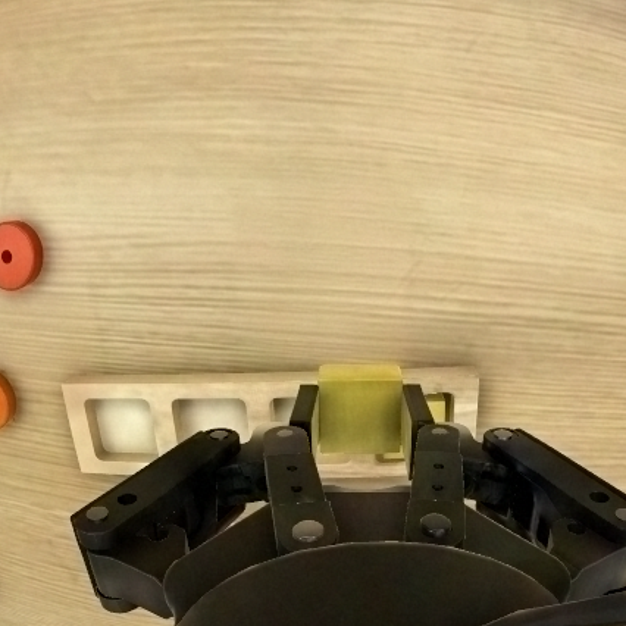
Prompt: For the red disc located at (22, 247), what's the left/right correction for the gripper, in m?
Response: 0.172 m to the left.

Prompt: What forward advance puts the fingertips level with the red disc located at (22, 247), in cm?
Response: About 5.8 cm.

